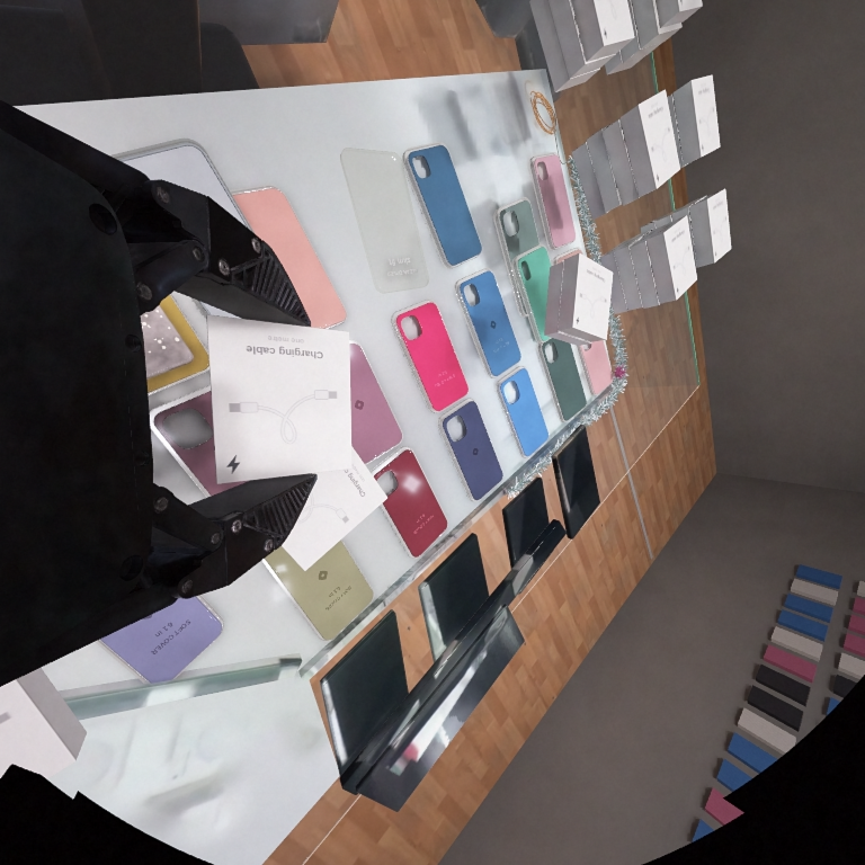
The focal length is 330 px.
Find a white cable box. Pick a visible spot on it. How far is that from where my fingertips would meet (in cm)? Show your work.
Where the fingertips would meet: at (300, 401), depth ≈ 19.5 cm
White cable box: at (267, 371), depth ≈ 16.7 cm
Ahead = object depth − fingertip depth = 16.7 − 19.5 = -2.8 cm
Right of the fingertips ≈ -0.6 cm
Down from the fingertips ≈ -1.3 cm
Straight-line distance = √(ahead² + right² + down²) = √((-2.8)² + (-0.6)² + (-1.3)²) = 3.1 cm
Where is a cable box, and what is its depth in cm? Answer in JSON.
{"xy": [627, 270], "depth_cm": 42.4}
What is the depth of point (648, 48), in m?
0.408
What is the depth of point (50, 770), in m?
0.174
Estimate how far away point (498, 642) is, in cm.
31.8
